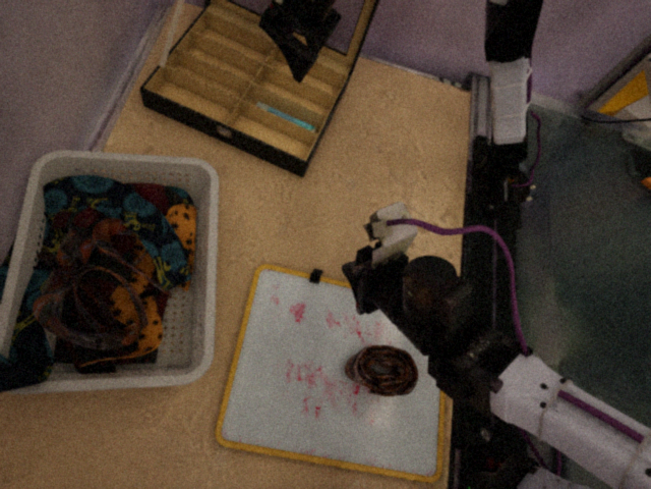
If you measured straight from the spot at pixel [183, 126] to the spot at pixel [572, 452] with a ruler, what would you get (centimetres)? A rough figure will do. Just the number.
78
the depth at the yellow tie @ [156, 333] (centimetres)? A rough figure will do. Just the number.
62
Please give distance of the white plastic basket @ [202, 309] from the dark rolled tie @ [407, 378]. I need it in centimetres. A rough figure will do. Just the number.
32
